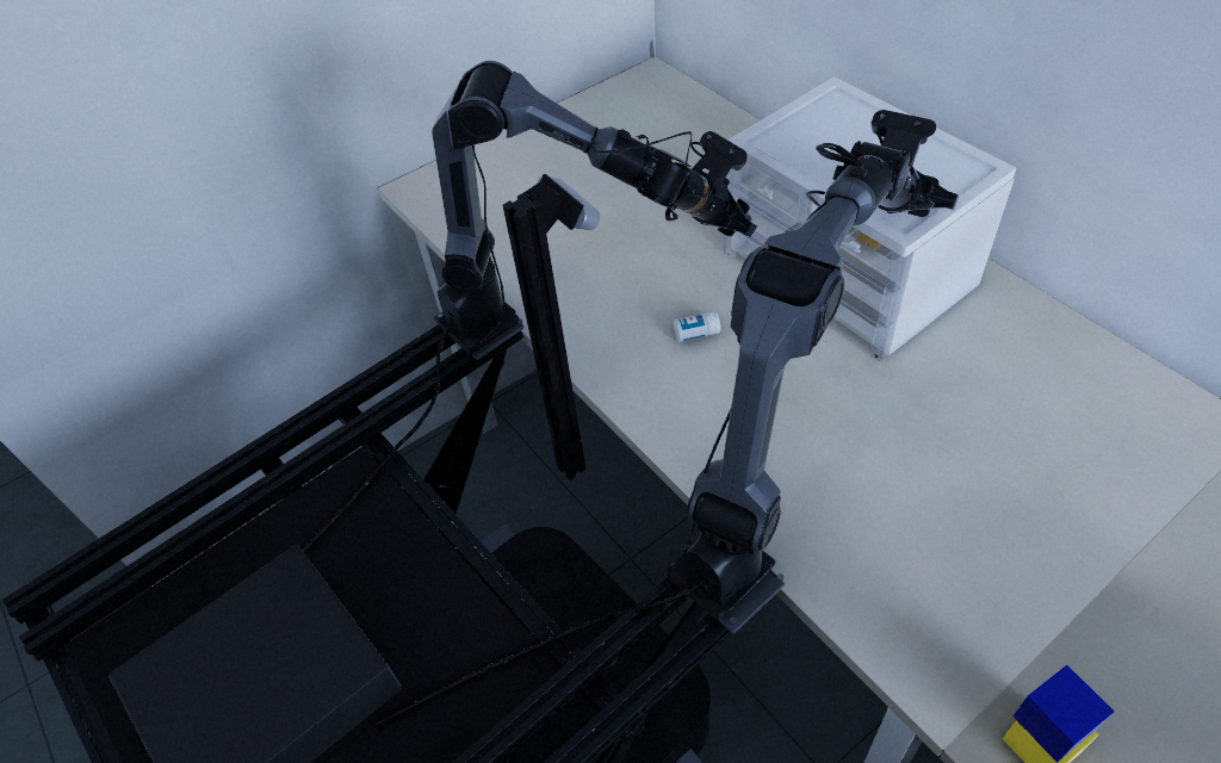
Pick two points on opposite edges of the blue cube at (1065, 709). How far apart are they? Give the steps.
Actual span ≈ 8.2 cm
Edge pixels: (1034, 739), (1089, 687)
Apparent span = sqrt((1089 - 1034)^2 + (739 - 687)^2) = 76 px
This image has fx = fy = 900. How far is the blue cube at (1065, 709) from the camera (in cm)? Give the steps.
Distance = focal length * actual span / apparent span = 900 * 8.2 / 76 = 97.1 cm
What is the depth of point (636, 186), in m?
1.20
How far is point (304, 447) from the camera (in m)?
2.09
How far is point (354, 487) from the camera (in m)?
1.33
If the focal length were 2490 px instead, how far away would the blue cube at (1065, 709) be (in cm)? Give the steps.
Distance = focal length * actual span / apparent span = 2490 * 8.2 / 76 = 268.7 cm
